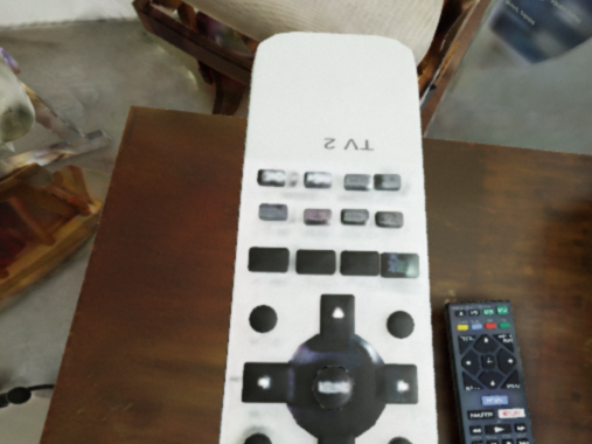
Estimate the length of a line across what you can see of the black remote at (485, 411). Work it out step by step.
Physical span: about 4.6 cm
Edge pixels: (454, 417), (527, 404)
Span in pixels = sqrt((527 - 454)^2 + (417 - 404)^2) = 74 px
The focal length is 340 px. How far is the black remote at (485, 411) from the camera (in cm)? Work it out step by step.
Distance from the camera = focal length * physical span / span in pixels = 340 * 4.6 / 74 = 21.1 cm
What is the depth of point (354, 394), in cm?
7.2
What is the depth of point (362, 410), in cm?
7.2
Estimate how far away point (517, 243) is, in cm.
25.7
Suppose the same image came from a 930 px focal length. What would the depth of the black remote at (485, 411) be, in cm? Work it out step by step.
Distance from the camera = focal length * physical span / span in pixels = 930 * 4.6 / 74 = 57.8 cm
